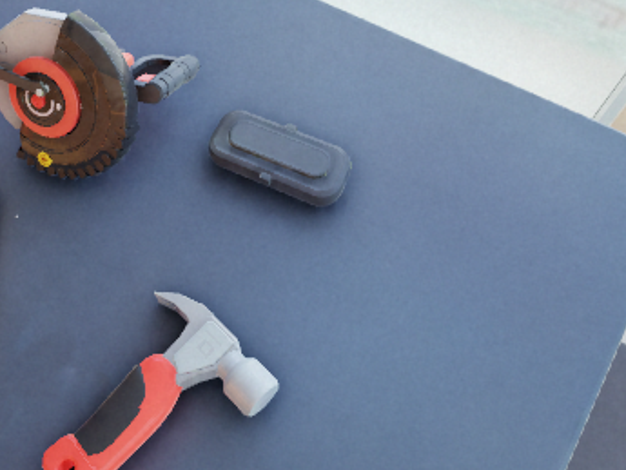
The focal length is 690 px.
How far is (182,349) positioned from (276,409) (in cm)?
7.5

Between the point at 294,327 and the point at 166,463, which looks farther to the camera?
the point at 294,327

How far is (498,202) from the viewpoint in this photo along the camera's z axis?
0.561 meters

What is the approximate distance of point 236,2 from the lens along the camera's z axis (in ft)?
2.060

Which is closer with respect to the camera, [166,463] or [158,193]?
[166,463]

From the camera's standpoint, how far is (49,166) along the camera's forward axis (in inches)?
20.76

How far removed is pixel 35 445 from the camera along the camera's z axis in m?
0.465

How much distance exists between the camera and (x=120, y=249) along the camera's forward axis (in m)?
0.524

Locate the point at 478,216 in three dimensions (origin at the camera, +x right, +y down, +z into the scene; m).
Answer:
(0.119, -0.017, 0.555)

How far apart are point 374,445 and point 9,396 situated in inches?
9.83

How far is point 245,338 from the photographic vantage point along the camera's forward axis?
505 millimetres

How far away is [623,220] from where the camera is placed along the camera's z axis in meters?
0.561

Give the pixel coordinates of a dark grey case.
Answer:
(311,178)

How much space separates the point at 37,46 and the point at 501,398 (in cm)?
40.5

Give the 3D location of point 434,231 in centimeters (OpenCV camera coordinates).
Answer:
(8.7, -0.5, 54.8)

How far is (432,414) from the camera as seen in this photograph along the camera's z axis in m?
0.496

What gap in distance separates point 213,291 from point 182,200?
0.259ft

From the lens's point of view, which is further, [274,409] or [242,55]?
[242,55]
